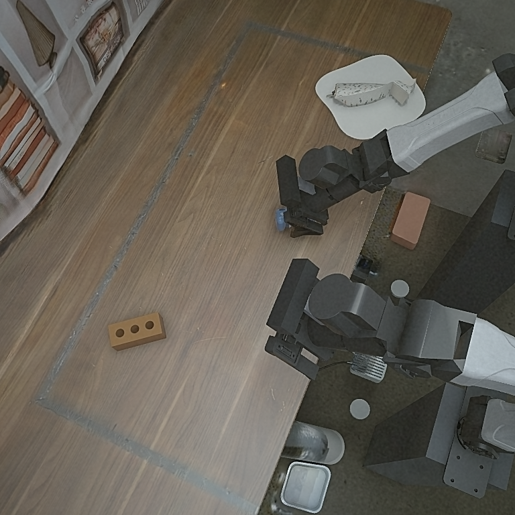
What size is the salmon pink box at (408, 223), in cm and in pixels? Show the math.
Actual size ≈ 21.6 cm
Edges: (401, 245), (419, 195)
Size in pixels = √((419 - 401)² + (245 - 195)²) = 53 px
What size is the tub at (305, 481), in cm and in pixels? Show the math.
Actual size ≈ 13.8 cm
Edges: (298, 508), (311, 464)
Size in pixels = √((311 - 298)² + (508 - 464)²) = 46 px
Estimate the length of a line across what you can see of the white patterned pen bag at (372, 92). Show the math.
Actual size ≈ 20.4 cm
Edges: (326, 96), (413, 90)
Size in pixels = √((413 - 326)² + (96 - 90)²) = 87 px
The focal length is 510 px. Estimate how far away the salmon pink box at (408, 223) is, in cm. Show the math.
Depth = focal length × actual size / size in pixels = 510 × 21.6 / 53 = 207.8 cm
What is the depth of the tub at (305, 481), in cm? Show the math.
Depth = focal length × actual size / size in pixels = 510 × 13.8 / 46 = 153.0 cm
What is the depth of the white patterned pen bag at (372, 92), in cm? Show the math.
Depth = focal length × actual size / size in pixels = 510 × 20.4 / 87 = 119.6 cm
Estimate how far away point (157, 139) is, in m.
1.206
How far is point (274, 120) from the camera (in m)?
1.207
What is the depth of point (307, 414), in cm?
176.9
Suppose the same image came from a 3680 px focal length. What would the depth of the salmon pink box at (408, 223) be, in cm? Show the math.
Depth = focal length × actual size / size in pixels = 3680 × 21.6 / 53 = 1499.8 cm
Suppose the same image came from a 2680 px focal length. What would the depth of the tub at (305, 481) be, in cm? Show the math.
Depth = focal length × actual size / size in pixels = 2680 × 13.8 / 46 = 804.0 cm
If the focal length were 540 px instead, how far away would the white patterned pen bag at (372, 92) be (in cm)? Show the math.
Depth = focal length × actual size / size in pixels = 540 × 20.4 / 87 = 126.6 cm
